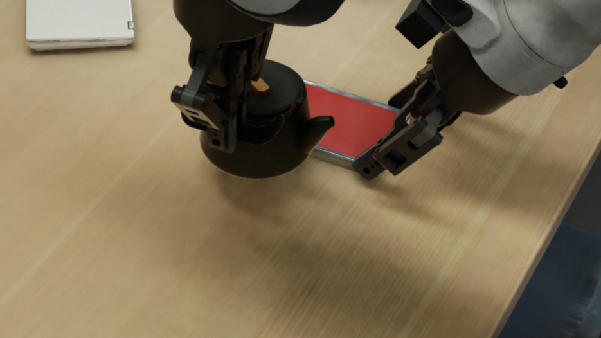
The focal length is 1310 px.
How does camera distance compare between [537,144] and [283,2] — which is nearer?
[283,2]

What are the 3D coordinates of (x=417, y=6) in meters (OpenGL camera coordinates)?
(0.088, 0.122, -0.983)

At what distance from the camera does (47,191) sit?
1.088 metres

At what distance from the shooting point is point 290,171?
3.490 feet

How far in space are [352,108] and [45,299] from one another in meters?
0.325

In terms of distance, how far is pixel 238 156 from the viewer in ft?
3.423

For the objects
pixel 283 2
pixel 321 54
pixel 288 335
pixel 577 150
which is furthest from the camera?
pixel 321 54

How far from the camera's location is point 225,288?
1.018 meters

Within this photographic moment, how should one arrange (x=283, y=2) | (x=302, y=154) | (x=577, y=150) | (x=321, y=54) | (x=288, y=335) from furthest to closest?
(x=321, y=54), (x=577, y=150), (x=302, y=154), (x=288, y=335), (x=283, y=2)

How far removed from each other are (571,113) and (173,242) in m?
0.387

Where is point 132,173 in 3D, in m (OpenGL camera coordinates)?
(-0.142, -0.004, -1.108)

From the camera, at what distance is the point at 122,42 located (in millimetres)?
1220

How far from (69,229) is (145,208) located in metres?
0.065

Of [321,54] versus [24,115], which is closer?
[24,115]

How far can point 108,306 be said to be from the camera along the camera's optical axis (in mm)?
1001

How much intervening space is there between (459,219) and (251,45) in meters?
0.256

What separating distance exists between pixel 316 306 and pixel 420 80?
236mm

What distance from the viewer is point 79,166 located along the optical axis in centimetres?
111.1

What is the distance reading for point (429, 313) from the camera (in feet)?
3.307

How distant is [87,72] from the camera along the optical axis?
1.202 metres

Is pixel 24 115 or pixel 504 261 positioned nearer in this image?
pixel 504 261

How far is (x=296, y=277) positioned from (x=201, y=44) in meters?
0.227

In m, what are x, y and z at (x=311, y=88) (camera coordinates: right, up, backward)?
(0.010, 0.072, -1.175)
